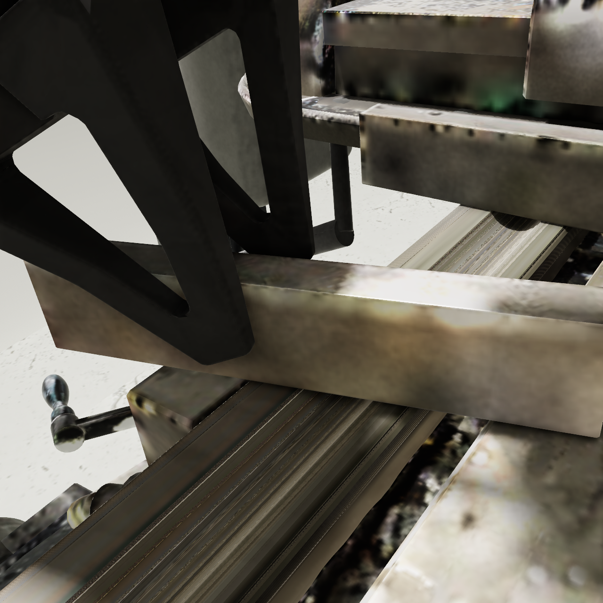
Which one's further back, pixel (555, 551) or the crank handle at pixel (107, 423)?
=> crank handle at pixel (107, 423)
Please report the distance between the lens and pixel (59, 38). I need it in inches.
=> 3.5
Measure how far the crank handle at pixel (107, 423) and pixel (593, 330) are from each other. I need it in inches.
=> 19.1
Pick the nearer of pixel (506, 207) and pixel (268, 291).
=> pixel (268, 291)
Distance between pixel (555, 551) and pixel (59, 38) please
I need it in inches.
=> 4.7
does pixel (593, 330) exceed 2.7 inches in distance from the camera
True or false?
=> True.
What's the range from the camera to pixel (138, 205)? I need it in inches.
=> 4.4
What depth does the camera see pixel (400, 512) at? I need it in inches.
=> 5.9
